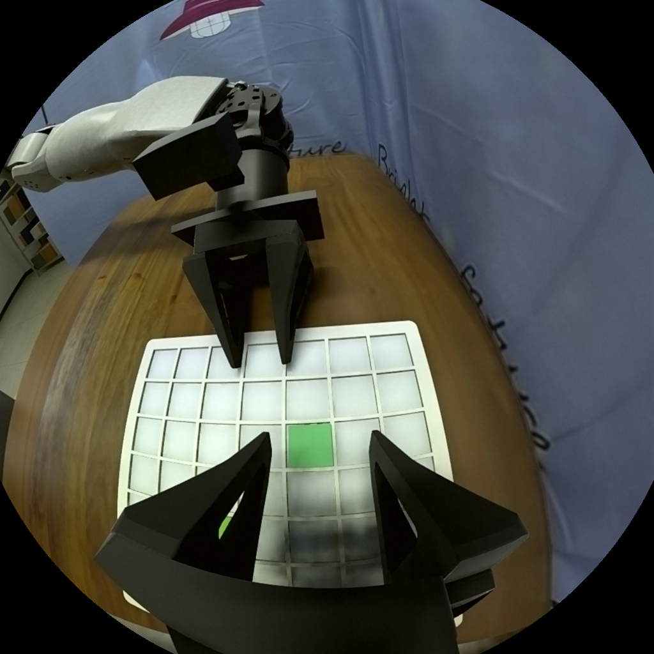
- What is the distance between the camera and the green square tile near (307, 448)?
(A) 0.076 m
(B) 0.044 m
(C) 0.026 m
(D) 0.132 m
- D
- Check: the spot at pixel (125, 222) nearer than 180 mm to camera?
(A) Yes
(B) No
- B
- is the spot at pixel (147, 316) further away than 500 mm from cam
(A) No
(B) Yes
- A
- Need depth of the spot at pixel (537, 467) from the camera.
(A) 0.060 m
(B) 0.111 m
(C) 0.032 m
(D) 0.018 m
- B
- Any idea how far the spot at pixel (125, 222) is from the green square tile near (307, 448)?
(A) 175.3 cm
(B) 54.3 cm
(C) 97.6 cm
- B
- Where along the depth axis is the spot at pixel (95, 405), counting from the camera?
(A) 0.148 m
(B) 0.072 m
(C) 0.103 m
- A
